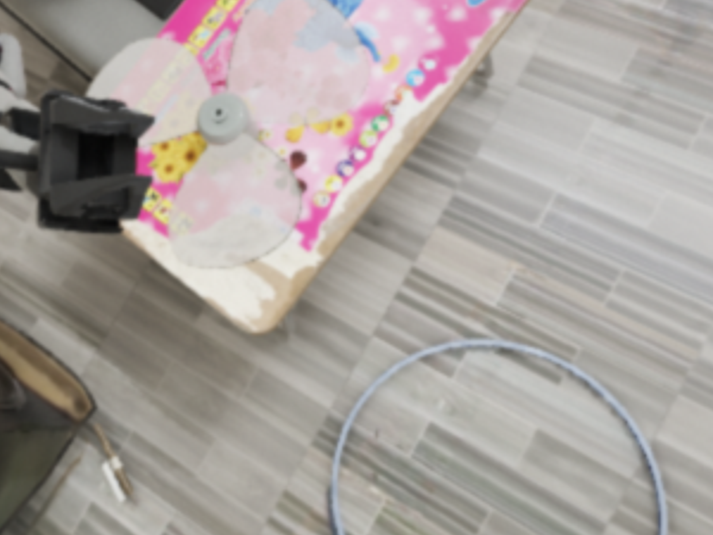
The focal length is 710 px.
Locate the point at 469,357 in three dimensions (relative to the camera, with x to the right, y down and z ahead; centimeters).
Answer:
(15.9, 13.6, 112.6)

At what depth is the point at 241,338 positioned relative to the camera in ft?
3.826

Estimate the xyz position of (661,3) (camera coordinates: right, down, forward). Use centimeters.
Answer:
(46.3, -41.5, 122.3)

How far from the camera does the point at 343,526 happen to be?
1087 millimetres

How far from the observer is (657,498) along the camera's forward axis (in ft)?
3.480

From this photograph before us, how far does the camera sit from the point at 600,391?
1.087 meters

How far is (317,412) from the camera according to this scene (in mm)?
1128

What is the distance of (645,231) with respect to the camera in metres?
1.145

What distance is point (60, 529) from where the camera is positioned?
1.122 m

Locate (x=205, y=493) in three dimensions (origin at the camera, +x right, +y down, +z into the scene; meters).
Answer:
(-0.245, 0.361, 1.115)

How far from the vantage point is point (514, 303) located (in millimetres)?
1139

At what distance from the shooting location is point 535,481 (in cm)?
107.9
